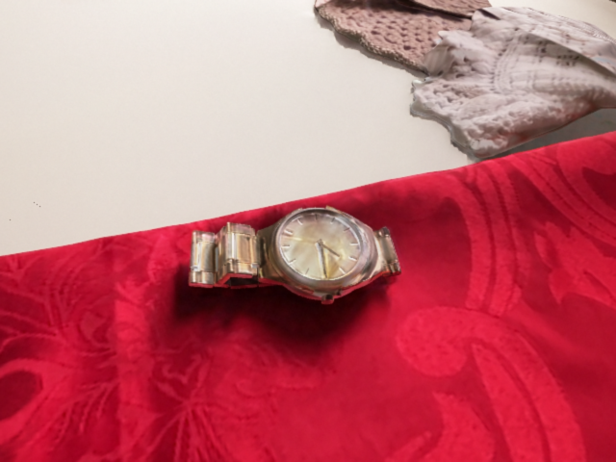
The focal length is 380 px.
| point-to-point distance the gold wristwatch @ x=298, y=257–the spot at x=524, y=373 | 0.094 metres. |
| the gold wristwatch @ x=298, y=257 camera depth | 0.145 metres. |
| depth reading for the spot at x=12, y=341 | 0.126 metres. |
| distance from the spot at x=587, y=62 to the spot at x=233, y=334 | 0.322 metres. |
